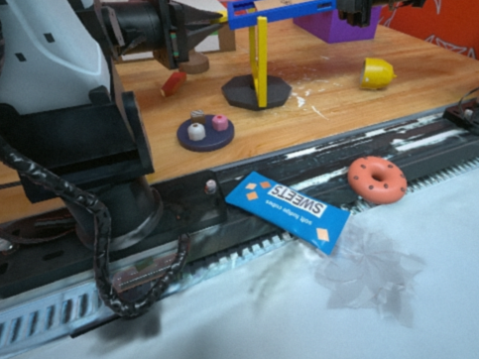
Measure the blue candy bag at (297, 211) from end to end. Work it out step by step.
Actual size ≈ 12.6 cm
Opposite edges: (240, 183), (340, 233)
Apparent size = √((340 - 240)² + (233 - 183)²) = 112 px
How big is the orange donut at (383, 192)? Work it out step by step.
Actual size ≈ 6.6 cm
Opposite edges: (348, 179), (405, 179)
Apparent size = 405 - 348 = 57 px
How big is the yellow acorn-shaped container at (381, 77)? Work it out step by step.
Actual size ≈ 7.0 cm
Opposite edges: (361, 72), (396, 76)
Apparent size = √((396 - 361)² + (76 - 72)²) = 35 px
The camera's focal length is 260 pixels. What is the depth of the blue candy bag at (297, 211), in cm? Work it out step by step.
Distance = focal length × actual size / apparent size = 260 × 12.6 / 112 = 29.2 cm
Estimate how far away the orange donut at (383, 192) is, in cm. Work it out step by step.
Distance = focal length × actual size / apparent size = 260 × 6.6 / 57 = 30.1 cm
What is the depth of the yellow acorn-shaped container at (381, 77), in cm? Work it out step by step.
Distance = focal length × actual size / apparent size = 260 × 7.0 / 35 = 52.0 cm
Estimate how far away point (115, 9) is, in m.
0.301
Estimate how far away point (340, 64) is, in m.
0.636
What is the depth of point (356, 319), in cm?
20.9
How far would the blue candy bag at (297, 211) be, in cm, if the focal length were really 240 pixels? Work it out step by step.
Distance = focal length × actual size / apparent size = 240 × 12.6 / 112 = 27.0 cm
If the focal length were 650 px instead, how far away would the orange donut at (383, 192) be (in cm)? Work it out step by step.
Distance = focal length × actual size / apparent size = 650 × 6.6 / 57 = 75.3 cm
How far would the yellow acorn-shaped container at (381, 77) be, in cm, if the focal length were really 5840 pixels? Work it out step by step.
Distance = focal length × actual size / apparent size = 5840 × 7.0 / 35 = 1168.0 cm
